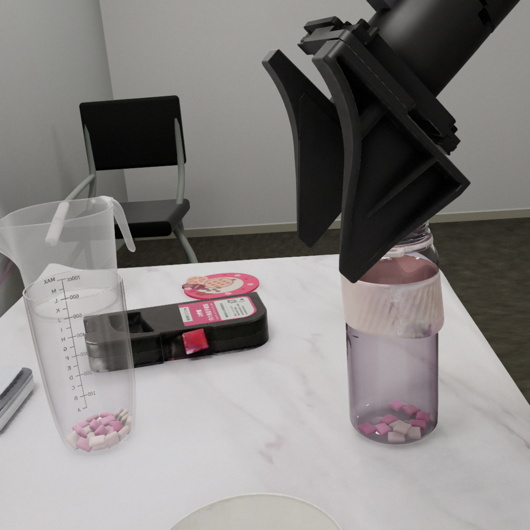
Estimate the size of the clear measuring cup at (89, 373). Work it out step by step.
Physical span: about 17.0 cm
Edge pixels: (69, 271), (106, 453)
Span in pixels = sqrt((106 - 69)^2 + (453 - 271)^2) = 186 px
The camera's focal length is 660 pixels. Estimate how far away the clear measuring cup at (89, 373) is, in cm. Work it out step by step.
Distance from the camera = focal length * physical span / span in pixels = 660 * 17.0 / 186 = 60.3 cm
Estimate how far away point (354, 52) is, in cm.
30.4
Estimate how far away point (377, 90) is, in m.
0.311
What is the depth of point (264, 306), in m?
0.815
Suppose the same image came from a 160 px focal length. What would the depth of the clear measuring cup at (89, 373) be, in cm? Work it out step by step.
Distance from the camera = focal length * physical span / span in pixels = 160 * 17.0 / 186 = 14.6 cm
